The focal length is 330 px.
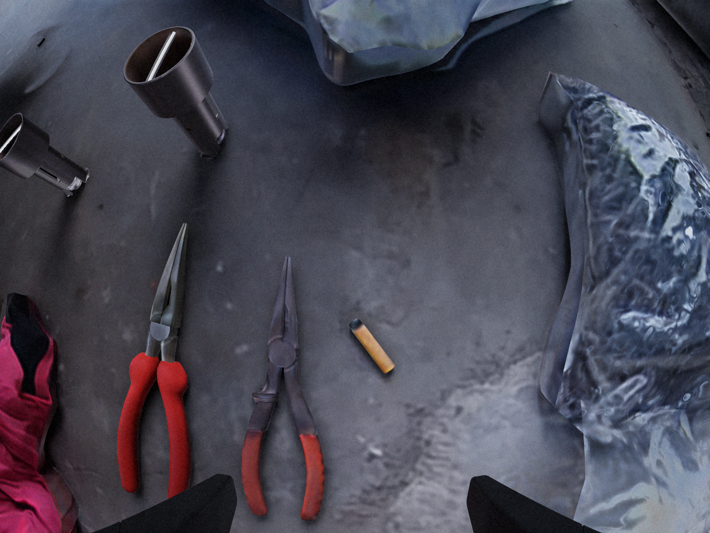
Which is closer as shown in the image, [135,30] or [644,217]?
[644,217]

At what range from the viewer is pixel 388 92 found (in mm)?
225

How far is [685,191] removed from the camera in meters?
0.12

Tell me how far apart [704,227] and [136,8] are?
56.1 cm

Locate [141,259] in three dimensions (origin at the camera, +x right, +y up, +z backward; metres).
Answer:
(-0.150, 0.005, -0.201)

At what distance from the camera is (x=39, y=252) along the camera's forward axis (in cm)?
19.8

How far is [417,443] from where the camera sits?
0.18m

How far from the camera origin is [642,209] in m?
0.13

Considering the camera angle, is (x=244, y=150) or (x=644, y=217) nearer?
(x=644, y=217)

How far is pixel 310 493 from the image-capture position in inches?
6.64

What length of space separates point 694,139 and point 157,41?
54.4 centimetres

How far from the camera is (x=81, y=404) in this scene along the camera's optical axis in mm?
180

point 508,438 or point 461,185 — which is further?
point 461,185

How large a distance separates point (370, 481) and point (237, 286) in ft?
0.49

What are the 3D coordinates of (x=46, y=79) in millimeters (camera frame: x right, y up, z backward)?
(-376, 228, -233)

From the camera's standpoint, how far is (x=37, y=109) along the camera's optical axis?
225mm

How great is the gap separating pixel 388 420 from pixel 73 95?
421 millimetres
